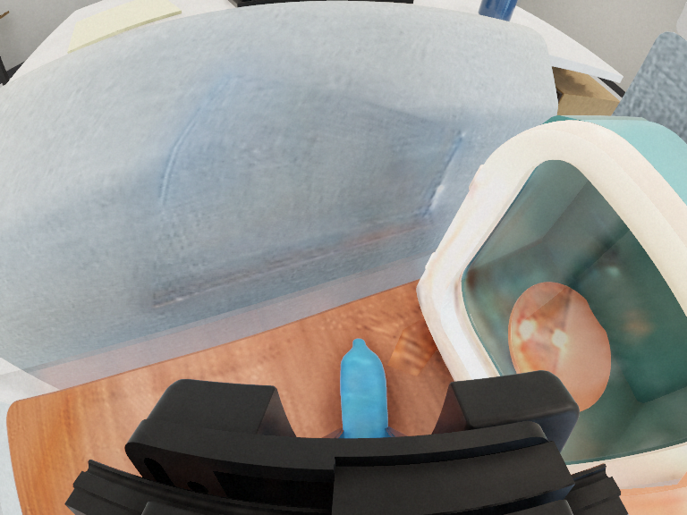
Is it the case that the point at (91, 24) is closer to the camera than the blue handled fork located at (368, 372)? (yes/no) No.
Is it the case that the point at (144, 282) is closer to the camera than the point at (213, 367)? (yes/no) No.
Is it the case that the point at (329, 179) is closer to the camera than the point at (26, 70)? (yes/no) Yes.
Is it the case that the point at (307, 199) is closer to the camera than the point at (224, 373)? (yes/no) No.
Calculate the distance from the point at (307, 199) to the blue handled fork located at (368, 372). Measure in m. 0.137 metres.
